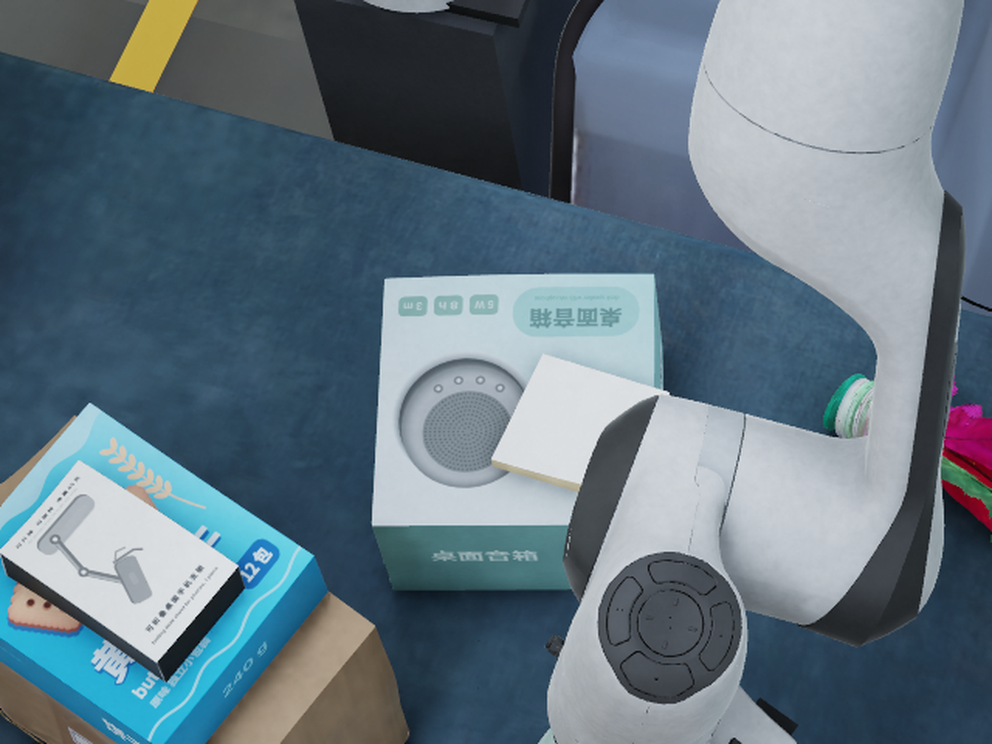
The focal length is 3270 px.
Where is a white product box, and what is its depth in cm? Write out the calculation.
Location: (84, 572)
Endpoints: (35, 511), (210, 629)
Size in pixels = √((210 - 35)² + (629 - 511)²) = 211 px
True size ≈ 11.4 cm
Distance = focal length · true size / size in pixels = 3270 · 11.4 / 211 = 176.7 cm
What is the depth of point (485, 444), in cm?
187.5
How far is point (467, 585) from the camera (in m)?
1.932
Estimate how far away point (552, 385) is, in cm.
187.6
